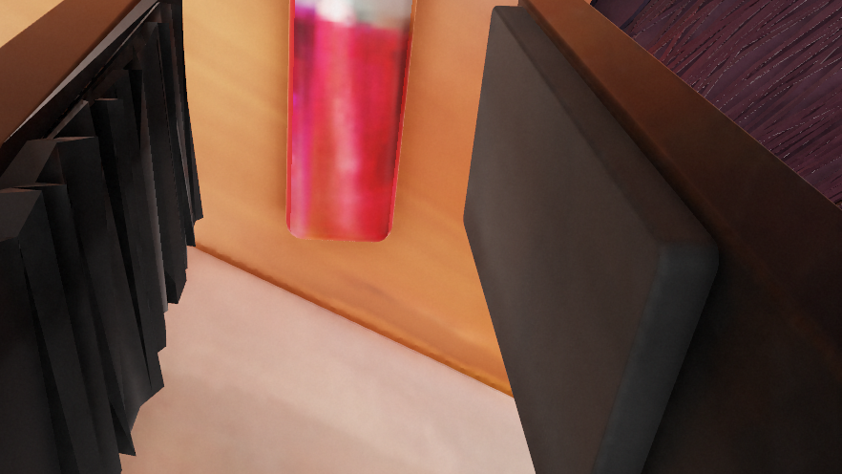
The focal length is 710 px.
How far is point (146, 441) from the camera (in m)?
0.10
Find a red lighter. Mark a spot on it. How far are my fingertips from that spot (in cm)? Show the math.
Where the fingertips would meet: pixel (335, 117), depth ≈ 8.0 cm
Red lighter: pixel (368, 38), depth ≈ 11.7 cm
Forward = object depth − fingertip depth = 11.7 − 8.0 = 3.7 cm
Right of the fingertips ≈ 0.5 cm
Down from the fingertips ≈ -1.8 cm
Straight-line distance = √(forward² + right² + down²) = √(3.7² + 0.5² + (-1.8)²) = 4.1 cm
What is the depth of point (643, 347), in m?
0.04
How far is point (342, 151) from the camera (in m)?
0.13
